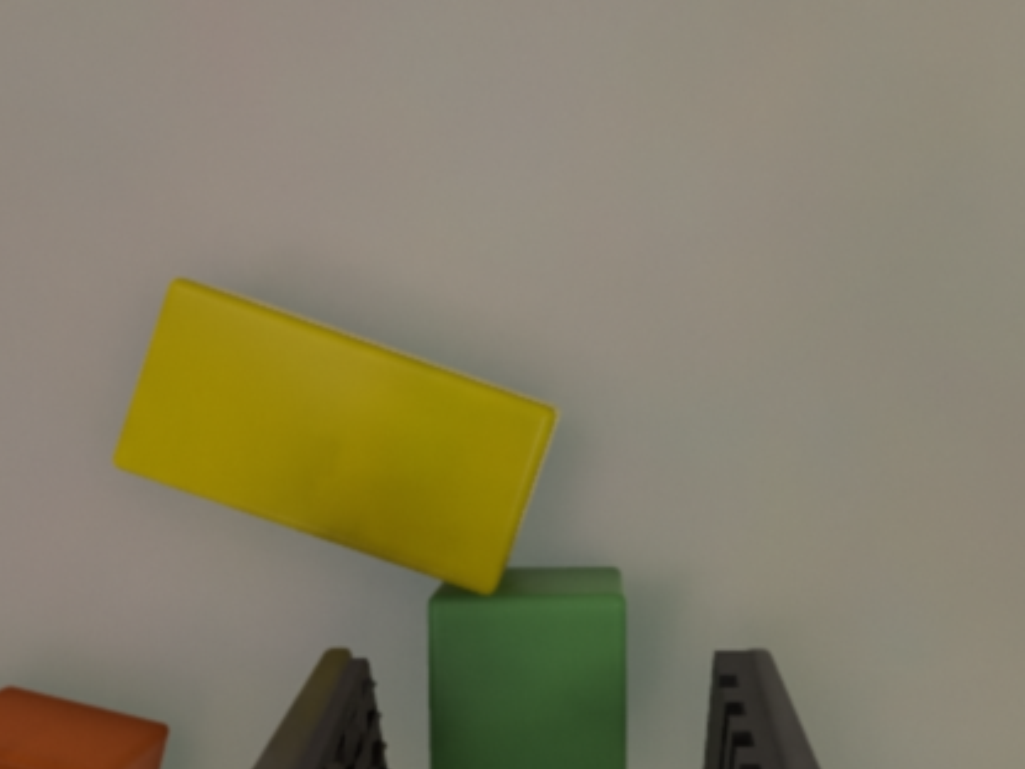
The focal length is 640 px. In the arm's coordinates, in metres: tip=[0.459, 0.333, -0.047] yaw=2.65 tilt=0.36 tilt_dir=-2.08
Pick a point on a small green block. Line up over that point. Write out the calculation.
Small green block: at (530, 698)
Where the gripper would land: (552, 695)
Gap right in the picture ≈ -0.003 m
Gap up in the picture ≈ -0.001 m
Picture right, in the arm's axes = (cos(yaw), sin(yaw)) = (cos(2.65), sin(2.65)) = (-0.882, 0.472)
Picture up, in the arm's axes = (-sin(yaw), cos(yaw)) = (-0.472, -0.882)
Move = gap right × picture right + gap up × picture up = -0.003 × (-0.882, 0.472) + (-0.001) × (-0.472, -0.882) = (0.003, -0.001) m
Target = tip + move = (0.459, 0.333) + (0.003, -0.001) = (0.462, 0.332) m
Distance to move = √(0.003² + (-0.001)²) = 0.003 m
Lined up before the move (within 0.02 m)? 0.003 < 0.02, so yes
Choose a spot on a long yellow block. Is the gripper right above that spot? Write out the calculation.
Long yellow block: at (346, 447)
Where the gripper would land: (552, 695)
Gap right in the picture ≈ -0.029 m
Gap up in the picture ≈ 0.035 m
Picture right, in the arm's axes = (cos(yaw), sin(yaw)) = (cos(2.65), sin(2.65)) = (-0.882, 0.472)
Picture up, in the arm's axes = (-sin(yaw), cos(yaw)) = (-0.472, -0.882)
Move = gap right × picture right + gap up × picture up = -0.029 × (-0.882, 0.472) + 0.035 × (-0.472, -0.882) = (0.009, -0.045) m
Target = tip + move = (0.459, 0.333) + (0.009, -0.045) = (0.468, 0.288) m
Distance to move = √(0.009² + (-0.045)²) = 0.046 m
Lined up (within 0.02 m)? 0.046 ≥ 0.02, so no
